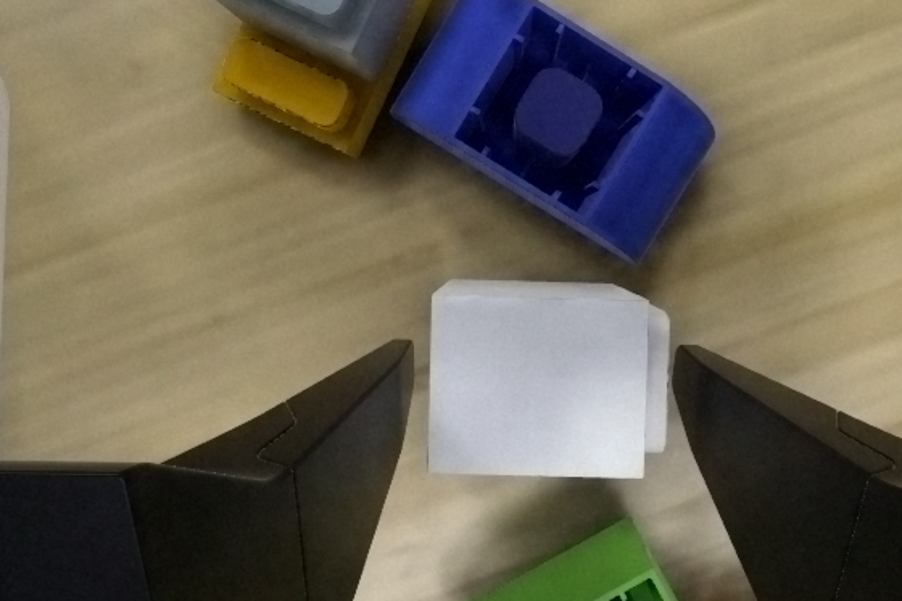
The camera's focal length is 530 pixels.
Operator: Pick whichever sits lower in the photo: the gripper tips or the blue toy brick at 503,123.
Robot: In the photo, the gripper tips appear lower than the blue toy brick at 503,123.
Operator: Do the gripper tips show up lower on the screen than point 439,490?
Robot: No.
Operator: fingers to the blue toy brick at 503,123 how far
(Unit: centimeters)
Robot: My estimate: 5cm.
